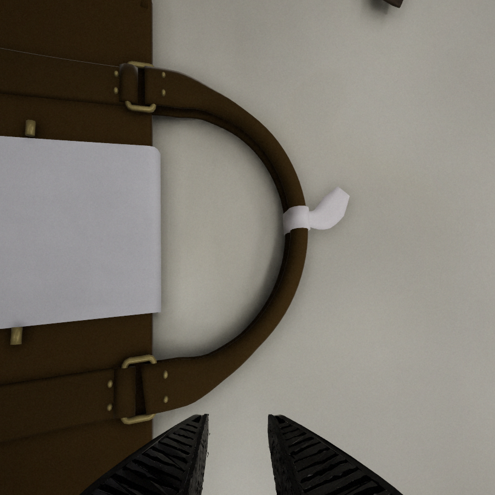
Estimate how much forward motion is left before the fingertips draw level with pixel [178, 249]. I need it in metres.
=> About 0.118 metres
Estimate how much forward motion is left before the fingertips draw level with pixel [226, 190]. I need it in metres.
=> About 0.140 metres
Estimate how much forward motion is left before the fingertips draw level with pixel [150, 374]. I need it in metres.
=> About 0.064 metres
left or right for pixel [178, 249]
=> Left
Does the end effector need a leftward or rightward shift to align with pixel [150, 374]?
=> Left
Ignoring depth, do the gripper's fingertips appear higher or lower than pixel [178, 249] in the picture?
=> Lower
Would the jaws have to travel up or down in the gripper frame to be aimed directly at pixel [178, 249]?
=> Up
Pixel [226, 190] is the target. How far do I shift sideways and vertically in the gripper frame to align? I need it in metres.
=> 0.007 metres left / 0.093 metres up
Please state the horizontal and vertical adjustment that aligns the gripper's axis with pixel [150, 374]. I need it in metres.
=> 0.051 metres left / 0.018 metres down
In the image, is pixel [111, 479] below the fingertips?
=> Yes
